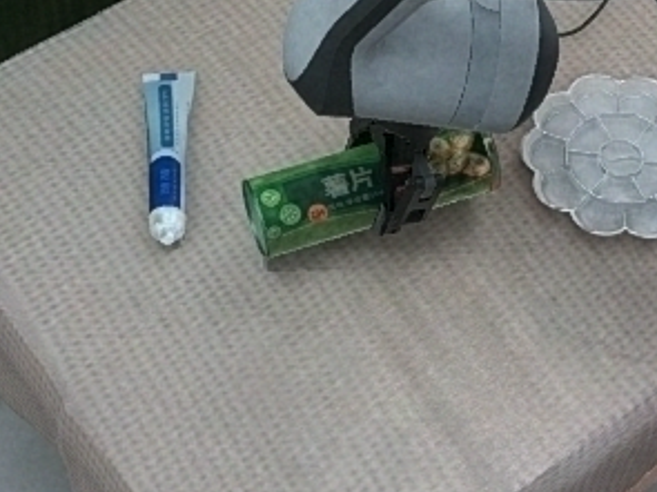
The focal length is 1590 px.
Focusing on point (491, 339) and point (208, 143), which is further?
point (208, 143)

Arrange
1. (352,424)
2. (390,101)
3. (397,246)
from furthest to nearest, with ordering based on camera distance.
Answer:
1. (397,246)
2. (352,424)
3. (390,101)

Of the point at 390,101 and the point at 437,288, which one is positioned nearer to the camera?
the point at 390,101

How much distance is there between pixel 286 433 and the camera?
4.157 ft

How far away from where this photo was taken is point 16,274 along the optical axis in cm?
134.9

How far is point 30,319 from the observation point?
132.6 centimetres

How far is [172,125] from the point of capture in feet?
4.62

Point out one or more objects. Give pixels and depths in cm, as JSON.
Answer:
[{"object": "green chips can", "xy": [326, 205], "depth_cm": 128.1}, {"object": "white flower shaped tray", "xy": [633, 183], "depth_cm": 138.6}]

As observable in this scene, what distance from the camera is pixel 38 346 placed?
51.65 inches

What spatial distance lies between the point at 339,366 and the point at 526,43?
37.0cm

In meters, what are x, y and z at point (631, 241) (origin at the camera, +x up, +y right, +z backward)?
(0.004, 0.261, -1.359)

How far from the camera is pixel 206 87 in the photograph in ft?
4.77

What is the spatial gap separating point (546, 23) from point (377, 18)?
0.529ft

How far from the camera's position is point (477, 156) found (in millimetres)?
1303

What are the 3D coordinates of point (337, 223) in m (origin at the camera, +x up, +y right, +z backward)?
(0.018, 0.007, -1.291)

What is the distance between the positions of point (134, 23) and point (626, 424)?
0.59 m

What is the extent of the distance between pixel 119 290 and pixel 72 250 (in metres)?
0.06

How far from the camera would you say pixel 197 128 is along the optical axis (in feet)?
4.69
